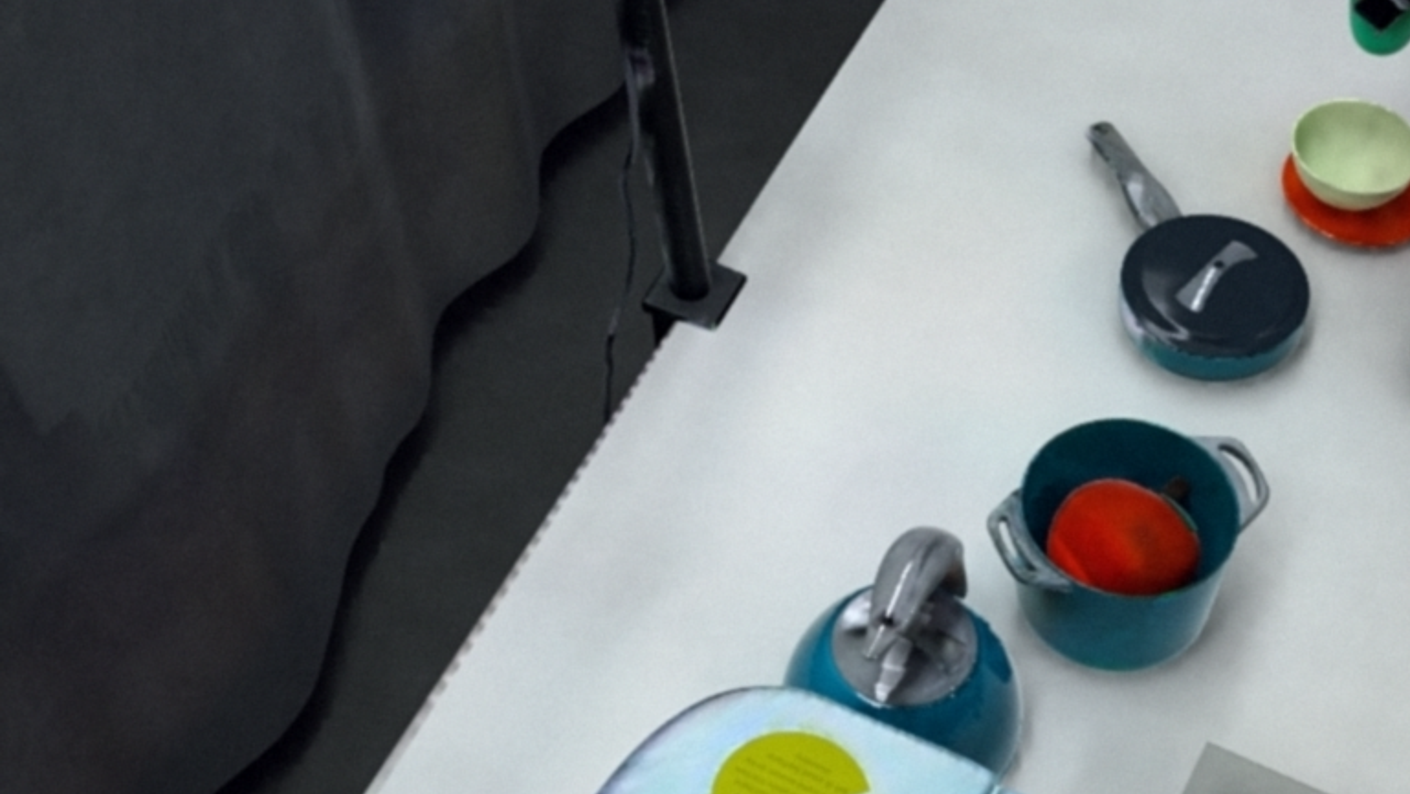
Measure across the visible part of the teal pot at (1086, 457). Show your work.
True span ≈ 13.2 cm
Opposite edges: (1054, 650), (1170, 429)
Span in the image = √((1170 - 1054)² + (650 - 429)²) = 250 px
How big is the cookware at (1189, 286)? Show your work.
True span ≈ 11.2 cm
Opposite edges: (1120, 286), (1308, 286)
Span in the image = 1308 - 1120 = 188 px
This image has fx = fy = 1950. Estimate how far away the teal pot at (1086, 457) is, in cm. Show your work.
Depth = focal length × true span / span in the image = 1950 × 13.2 / 250 = 103.0 cm
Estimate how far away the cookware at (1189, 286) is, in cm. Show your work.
Depth = focal length × true span / span in the image = 1950 × 11.2 / 188 = 116.2 cm
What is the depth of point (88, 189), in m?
1.297
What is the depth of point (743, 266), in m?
1.187
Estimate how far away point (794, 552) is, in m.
1.075
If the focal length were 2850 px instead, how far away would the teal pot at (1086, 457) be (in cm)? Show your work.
Depth = focal length × true span / span in the image = 2850 × 13.2 / 250 = 150.5 cm
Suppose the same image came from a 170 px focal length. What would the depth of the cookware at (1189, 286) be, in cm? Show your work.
Depth = focal length × true span / span in the image = 170 × 11.2 / 188 = 10.1 cm
